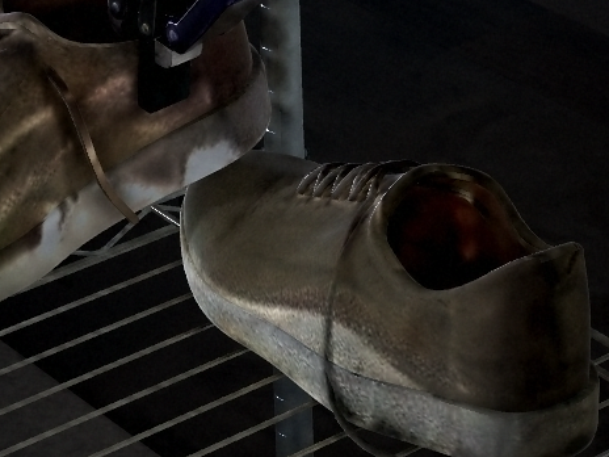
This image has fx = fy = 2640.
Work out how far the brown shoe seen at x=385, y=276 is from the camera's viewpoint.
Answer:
Approximately 1.22 m
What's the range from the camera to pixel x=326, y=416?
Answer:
Approximately 2.31 m
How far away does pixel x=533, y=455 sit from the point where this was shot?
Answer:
Approximately 1.21 m
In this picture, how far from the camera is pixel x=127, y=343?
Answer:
Approximately 2.42 m
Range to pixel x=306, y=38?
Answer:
Approximately 2.96 m
